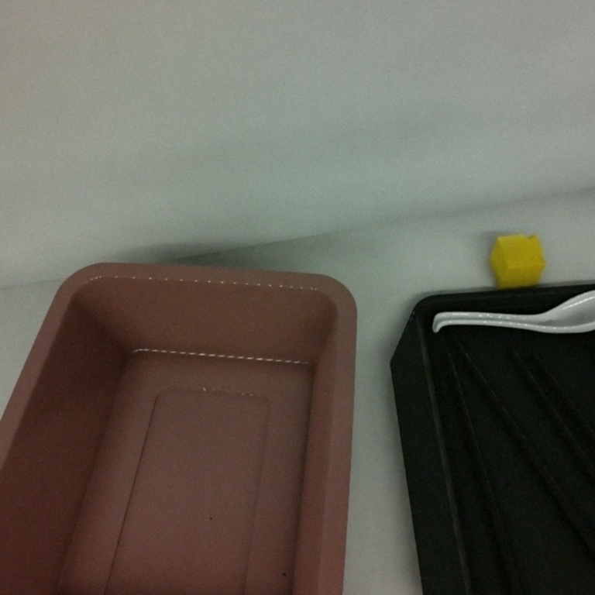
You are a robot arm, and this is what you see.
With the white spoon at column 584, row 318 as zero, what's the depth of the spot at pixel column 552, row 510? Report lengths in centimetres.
-7.0
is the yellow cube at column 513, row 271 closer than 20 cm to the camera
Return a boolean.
False
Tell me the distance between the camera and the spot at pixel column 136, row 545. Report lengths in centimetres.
37.5
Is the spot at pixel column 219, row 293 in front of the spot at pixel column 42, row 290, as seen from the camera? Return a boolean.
True
